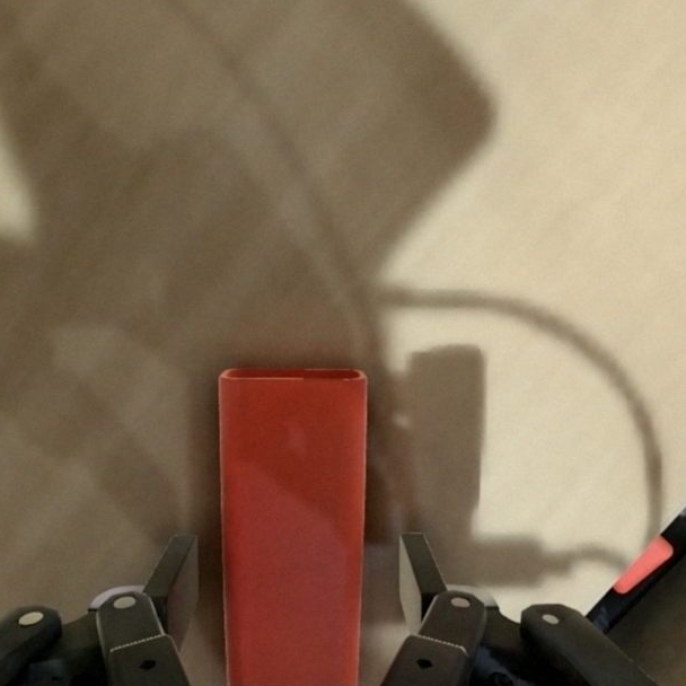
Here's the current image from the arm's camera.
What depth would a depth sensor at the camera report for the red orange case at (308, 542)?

16.3 cm

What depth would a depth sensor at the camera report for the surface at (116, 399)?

17.6 cm

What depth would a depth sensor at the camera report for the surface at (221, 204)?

17.2 cm

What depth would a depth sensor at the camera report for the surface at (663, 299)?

18.3 cm

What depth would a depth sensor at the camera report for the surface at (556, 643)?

11.7 cm

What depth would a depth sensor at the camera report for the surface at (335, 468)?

16.1 cm

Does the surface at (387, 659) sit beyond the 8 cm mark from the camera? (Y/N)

Y

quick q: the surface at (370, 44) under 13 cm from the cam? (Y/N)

N

